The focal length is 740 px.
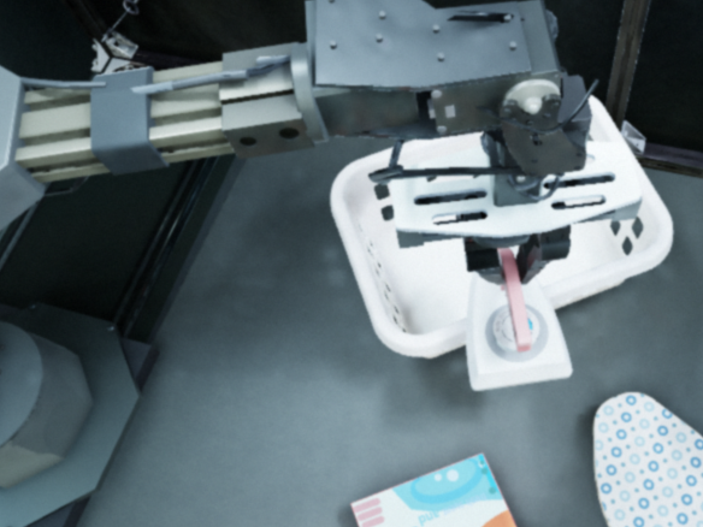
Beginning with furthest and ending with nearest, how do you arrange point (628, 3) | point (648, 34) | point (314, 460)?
1. point (314, 460)
2. point (648, 34)
3. point (628, 3)

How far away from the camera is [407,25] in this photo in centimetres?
33.5

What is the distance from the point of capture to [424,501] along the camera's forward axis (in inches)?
24.71

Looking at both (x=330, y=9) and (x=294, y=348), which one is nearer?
(x=330, y=9)

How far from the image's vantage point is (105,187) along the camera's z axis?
34.59 inches

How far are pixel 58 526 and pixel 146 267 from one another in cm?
25.6

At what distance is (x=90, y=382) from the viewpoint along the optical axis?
28.88 inches

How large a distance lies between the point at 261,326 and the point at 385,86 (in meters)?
0.476

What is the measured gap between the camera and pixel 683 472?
59.3cm

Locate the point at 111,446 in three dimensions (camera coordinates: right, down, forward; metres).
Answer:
(-0.211, 0.164, 0.702)

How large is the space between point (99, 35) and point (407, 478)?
0.618 metres

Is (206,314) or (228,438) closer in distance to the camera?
(228,438)

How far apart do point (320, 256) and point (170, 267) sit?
161mm

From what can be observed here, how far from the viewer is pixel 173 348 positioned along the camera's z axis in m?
0.772

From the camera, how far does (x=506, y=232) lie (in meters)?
0.425

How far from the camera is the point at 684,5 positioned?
1.930 feet

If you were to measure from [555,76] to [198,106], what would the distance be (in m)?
0.162

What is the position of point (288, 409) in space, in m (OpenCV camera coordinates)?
(-0.058, 0.139, 0.721)

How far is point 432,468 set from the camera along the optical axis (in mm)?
670

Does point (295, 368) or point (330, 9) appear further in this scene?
point (295, 368)

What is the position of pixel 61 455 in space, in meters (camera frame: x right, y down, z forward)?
(-0.252, 0.169, 0.700)

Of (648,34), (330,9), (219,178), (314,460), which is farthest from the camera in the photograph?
(219,178)

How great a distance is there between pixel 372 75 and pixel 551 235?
0.611 feet
